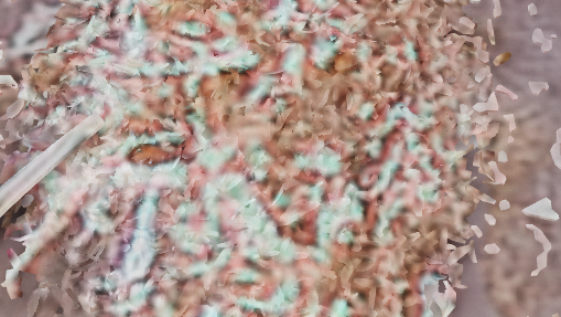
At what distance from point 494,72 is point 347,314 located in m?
0.095

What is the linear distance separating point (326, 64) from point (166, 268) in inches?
3.23

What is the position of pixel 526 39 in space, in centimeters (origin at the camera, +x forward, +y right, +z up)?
(28.5, 8.1, 3.9)

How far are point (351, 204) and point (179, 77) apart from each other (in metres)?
0.068

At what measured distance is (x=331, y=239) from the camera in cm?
25.3

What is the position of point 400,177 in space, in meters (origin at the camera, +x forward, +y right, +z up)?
(0.264, 0.037, -0.006)

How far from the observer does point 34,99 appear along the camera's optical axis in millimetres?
284

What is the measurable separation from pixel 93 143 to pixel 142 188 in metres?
0.027

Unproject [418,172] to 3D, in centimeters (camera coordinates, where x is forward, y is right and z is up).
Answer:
(26.3, 4.2, -0.4)

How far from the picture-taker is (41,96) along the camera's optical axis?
28.3 centimetres

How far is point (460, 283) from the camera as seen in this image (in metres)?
0.258

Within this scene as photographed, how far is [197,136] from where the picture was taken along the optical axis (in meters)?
0.262

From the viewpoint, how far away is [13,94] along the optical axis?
28.6cm

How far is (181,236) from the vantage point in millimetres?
253

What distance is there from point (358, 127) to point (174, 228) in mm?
65

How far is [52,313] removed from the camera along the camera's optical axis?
258 millimetres

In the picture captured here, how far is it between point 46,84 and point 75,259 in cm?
6.3

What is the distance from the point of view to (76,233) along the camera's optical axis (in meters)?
0.262
